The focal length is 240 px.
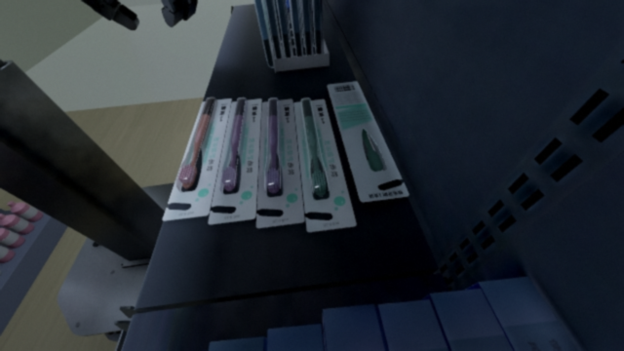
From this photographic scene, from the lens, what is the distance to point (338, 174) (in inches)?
11.50

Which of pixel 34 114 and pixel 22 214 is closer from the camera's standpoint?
pixel 34 114

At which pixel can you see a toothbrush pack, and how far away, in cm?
(322,146), 32.5 cm

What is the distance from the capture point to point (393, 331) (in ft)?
0.405

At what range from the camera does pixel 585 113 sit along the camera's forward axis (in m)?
0.099

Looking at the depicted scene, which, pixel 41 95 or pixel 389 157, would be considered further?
pixel 41 95

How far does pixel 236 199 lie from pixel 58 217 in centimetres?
65.1

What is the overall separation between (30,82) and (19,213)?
53.18 inches

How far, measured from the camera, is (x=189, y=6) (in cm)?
36.3

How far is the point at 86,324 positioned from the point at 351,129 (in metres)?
0.984

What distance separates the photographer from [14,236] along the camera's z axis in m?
1.232

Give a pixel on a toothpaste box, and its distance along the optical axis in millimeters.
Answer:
(517, 303), 128 millimeters

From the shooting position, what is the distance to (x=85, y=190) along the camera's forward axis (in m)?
0.561

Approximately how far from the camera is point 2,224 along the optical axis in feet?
3.995

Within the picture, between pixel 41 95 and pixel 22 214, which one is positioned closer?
pixel 41 95

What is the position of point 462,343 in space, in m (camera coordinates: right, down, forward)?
(0.075, 0.083, 0.118)

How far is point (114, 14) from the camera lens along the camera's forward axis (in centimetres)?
34.9

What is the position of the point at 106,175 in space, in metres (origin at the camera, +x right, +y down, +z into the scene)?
(-0.540, -0.001, 0.627)

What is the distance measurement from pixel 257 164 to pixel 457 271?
0.797 feet
